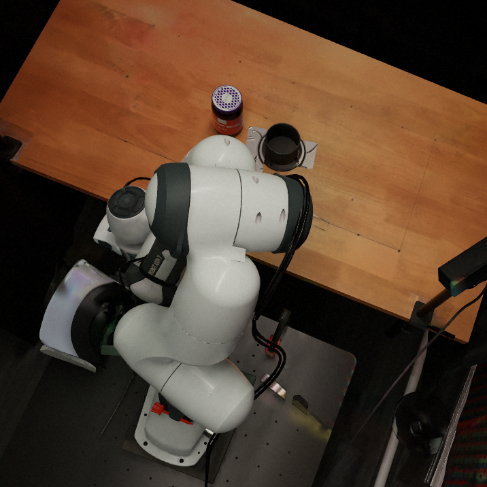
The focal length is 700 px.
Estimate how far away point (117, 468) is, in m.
1.45
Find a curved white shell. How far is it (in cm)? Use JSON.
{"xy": [78, 320], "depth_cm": 134.1}
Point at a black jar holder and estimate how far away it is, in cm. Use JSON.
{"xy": [268, 147], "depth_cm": 158.4}
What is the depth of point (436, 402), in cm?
237.6
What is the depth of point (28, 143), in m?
1.58
